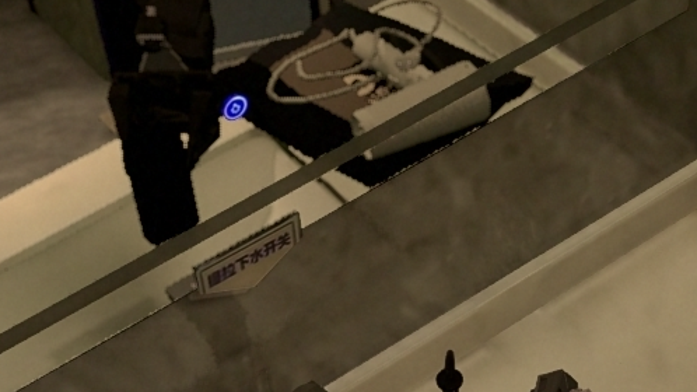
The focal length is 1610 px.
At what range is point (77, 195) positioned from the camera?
1203 mm

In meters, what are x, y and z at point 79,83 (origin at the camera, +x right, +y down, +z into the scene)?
(-0.191, -0.080, 1.146)

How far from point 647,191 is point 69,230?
0.74 meters

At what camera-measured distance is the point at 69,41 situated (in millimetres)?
1121

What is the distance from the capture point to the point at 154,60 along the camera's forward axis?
1.18m

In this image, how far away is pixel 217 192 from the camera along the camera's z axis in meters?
1.29

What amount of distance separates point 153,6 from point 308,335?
1.490ft

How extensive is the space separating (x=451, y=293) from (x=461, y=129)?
0.23 m

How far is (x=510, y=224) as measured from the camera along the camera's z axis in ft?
5.27

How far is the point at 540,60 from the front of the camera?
1.46 meters

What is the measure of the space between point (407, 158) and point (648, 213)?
411 millimetres

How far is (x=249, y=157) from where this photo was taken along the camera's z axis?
1295mm

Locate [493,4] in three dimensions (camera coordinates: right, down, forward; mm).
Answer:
(123, -162, 1377)

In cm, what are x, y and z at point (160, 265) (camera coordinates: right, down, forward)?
(-15.2, 5.6, 129.9)

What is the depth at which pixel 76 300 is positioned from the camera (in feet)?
4.14

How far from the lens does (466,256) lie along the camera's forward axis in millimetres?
1591
